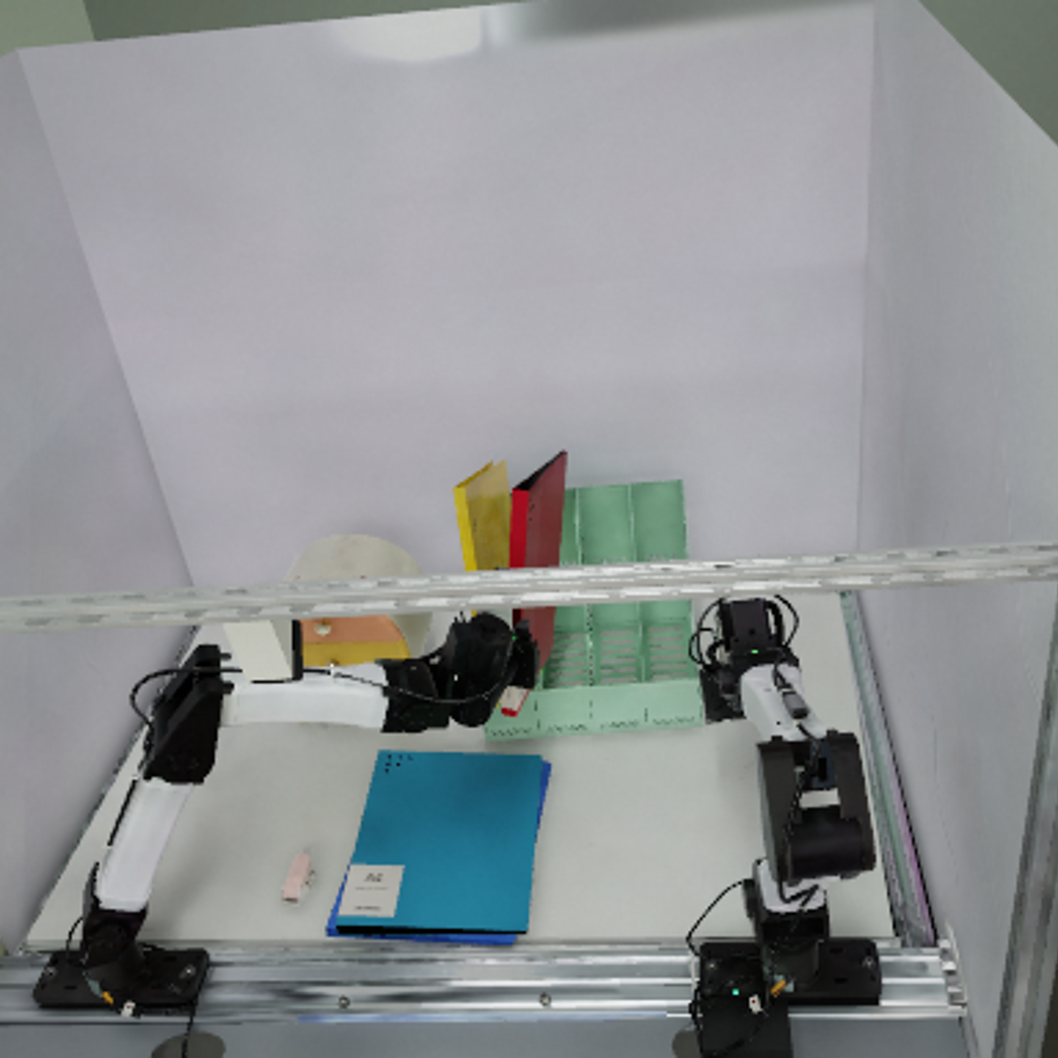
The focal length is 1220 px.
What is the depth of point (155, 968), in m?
1.471
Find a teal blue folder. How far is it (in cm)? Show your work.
Position in the image: (475, 838)
Edge pixels: (355, 840), (533, 851)
Size in pixels = sqrt((533 - 355)^2 + (851 - 840)^2) = 178 px
Real size ≈ 23.7 cm
Distance = focal length * real size / size in pixels = 1220 * 23.7 / 178 = 162.4 cm
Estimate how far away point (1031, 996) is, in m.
0.993
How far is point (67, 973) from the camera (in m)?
1.477
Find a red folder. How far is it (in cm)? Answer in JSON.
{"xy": [535, 538], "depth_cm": 157.7}
